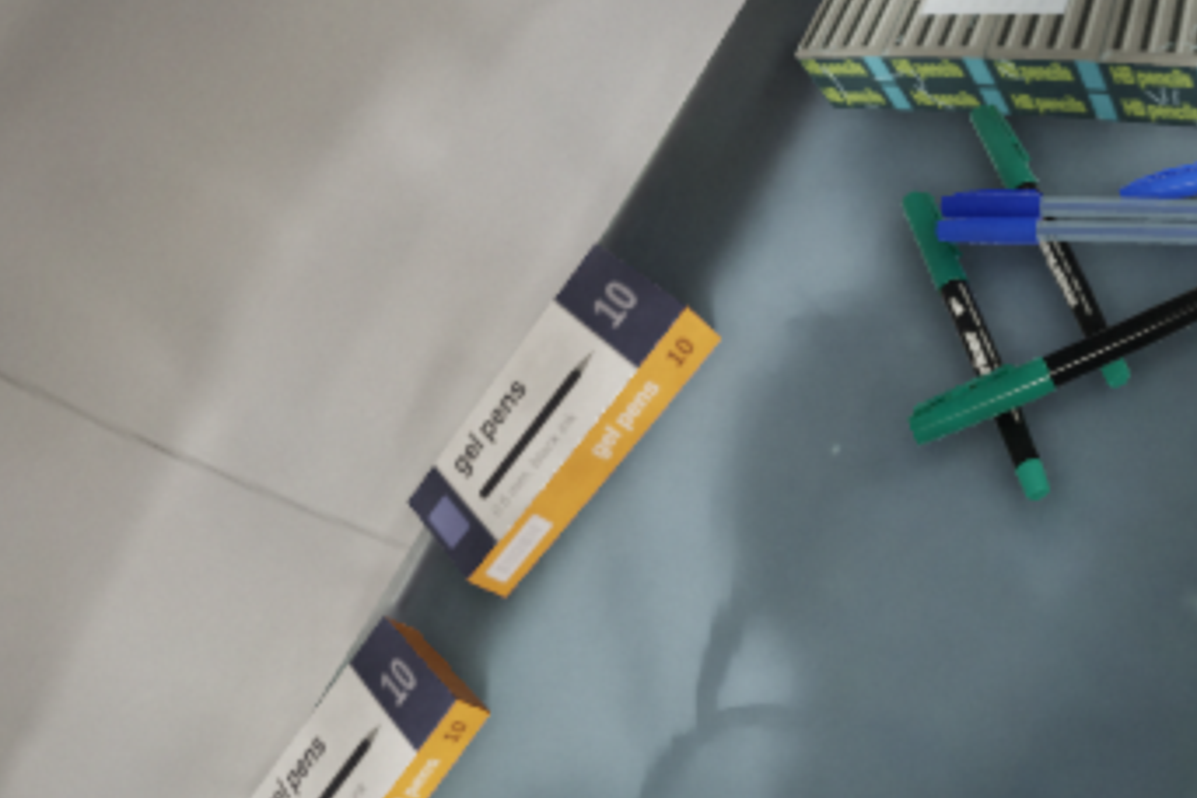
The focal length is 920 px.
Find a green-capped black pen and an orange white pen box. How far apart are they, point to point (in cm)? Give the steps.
Green-capped black pen: pixel (1093, 358), depth ≈ 26.2 cm
Orange white pen box: pixel (610, 390), depth ≈ 39.3 cm
Offset across the image ≈ 15.2 cm
Depth offset = 39.3 − 26.2 = 13.1 cm
Distance = √(offset across the image² + depth offset²) = √(15.2² + 13.1²) = 20.1 cm
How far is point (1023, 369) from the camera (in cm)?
27.5
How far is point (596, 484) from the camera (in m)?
0.405
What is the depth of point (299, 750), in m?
0.409
